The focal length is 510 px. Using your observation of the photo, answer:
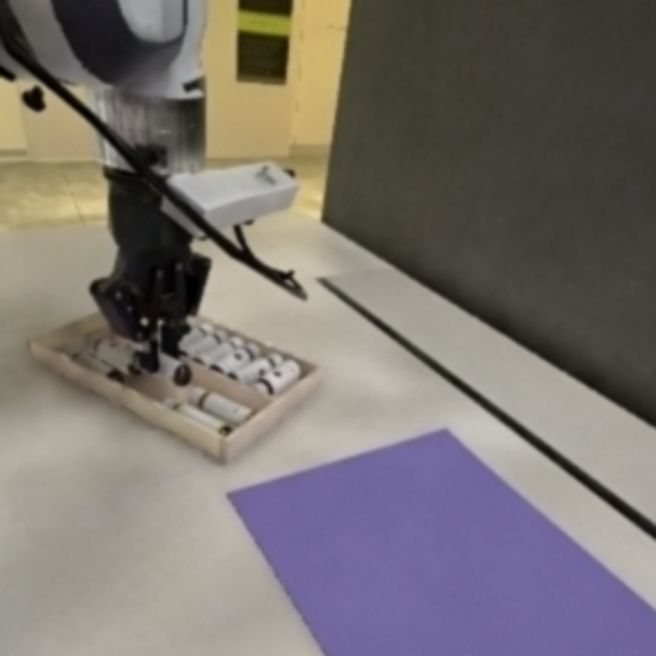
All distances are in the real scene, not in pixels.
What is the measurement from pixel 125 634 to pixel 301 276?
68.5 centimetres

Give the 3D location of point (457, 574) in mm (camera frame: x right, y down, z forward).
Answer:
(102, 202, 384)

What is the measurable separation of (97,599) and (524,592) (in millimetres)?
326

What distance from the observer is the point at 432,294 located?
0.915m

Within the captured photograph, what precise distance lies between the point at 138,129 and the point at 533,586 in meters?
0.452

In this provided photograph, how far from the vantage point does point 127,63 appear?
331 mm

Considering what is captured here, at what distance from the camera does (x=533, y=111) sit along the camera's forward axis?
2.662 ft

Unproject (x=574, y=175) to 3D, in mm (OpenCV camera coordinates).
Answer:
(294, -158, 762)

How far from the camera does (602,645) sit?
34.5 cm

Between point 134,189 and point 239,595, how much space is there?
1.046 ft

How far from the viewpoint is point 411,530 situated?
0.420m

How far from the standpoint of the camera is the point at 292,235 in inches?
43.39

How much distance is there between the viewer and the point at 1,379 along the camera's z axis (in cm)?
53.0

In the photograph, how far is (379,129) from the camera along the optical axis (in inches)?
42.27

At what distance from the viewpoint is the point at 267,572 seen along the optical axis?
356 mm

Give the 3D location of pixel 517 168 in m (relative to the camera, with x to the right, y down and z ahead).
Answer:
(0.246, -0.184, 0.832)
